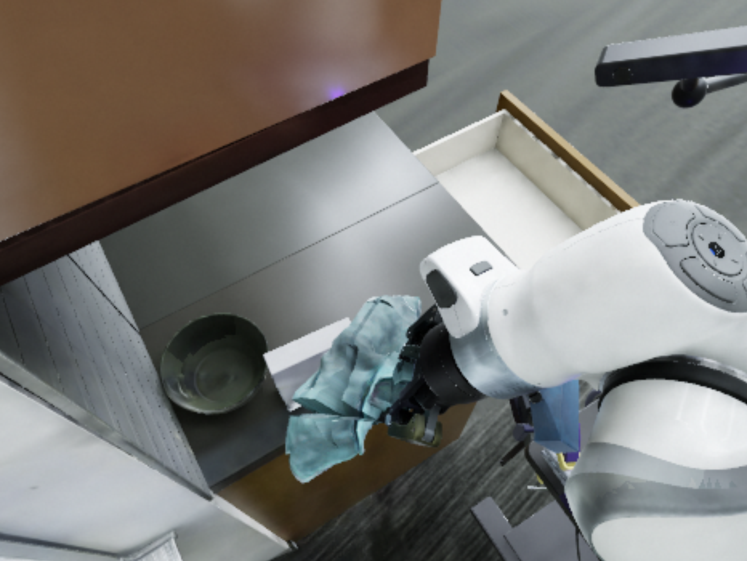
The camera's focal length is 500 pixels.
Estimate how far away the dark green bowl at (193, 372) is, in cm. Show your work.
Physical size ≈ 15.3 cm
Edge pixels: (214, 314), (214, 413)
Size in pixels = 413 − 314 = 99 px
Depth = focal length × physical size / size in pixels = 500 × 15.3 / 99 = 77.3 cm
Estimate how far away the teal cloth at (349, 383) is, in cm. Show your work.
Physical size ≈ 8.7 cm
Edge pixels: (320, 364), (386, 407)
Size in pixels = √((386 − 320)² + (407 − 364)²) = 79 px
Depth = focal length × physical size / size in pixels = 500 × 8.7 / 79 = 55.1 cm
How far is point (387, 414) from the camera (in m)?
0.514
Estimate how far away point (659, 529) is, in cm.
25.0
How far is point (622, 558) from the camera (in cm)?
27.2
